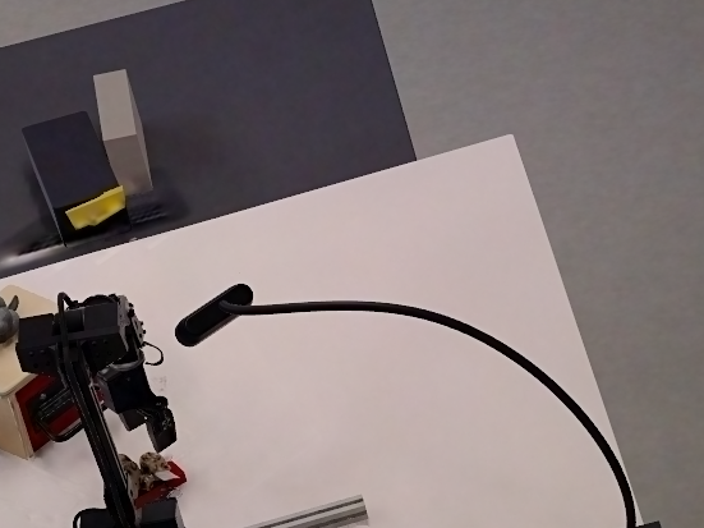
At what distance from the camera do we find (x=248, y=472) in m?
3.987

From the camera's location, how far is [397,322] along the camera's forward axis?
163.41 inches

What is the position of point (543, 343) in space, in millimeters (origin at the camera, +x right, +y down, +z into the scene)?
(217, 90, 4063)

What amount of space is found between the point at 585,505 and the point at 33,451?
26.44 inches

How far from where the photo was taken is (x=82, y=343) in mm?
3570

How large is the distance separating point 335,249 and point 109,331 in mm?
757

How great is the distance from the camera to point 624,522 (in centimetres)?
378.9

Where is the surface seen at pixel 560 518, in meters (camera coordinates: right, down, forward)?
(0.222, 0.271, 3.815)

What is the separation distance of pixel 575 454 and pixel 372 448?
0.235 meters

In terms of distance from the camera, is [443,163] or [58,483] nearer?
[58,483]

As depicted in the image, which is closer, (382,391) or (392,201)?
(382,391)

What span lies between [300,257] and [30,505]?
49.3 cm

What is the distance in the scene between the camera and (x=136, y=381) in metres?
3.895

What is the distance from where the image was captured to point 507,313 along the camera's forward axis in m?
4.121

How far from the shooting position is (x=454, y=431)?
3970 mm

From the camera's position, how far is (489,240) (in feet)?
13.916

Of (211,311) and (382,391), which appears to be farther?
(382,391)
